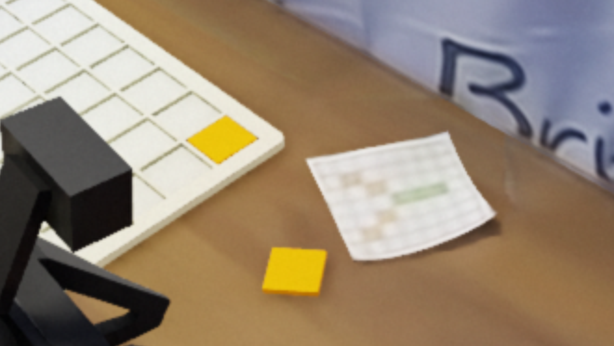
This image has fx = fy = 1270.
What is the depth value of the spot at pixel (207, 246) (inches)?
about 23.7 inches
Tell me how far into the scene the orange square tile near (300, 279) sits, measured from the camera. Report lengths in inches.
about 22.7 inches
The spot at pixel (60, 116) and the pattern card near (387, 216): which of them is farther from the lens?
the pattern card near (387, 216)
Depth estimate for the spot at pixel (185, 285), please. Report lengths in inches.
about 23.0 inches
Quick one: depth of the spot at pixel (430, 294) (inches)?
about 22.3 inches
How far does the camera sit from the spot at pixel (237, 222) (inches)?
about 24.1 inches
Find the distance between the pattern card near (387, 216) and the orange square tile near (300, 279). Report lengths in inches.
about 2.3 inches
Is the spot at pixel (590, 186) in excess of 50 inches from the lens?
no
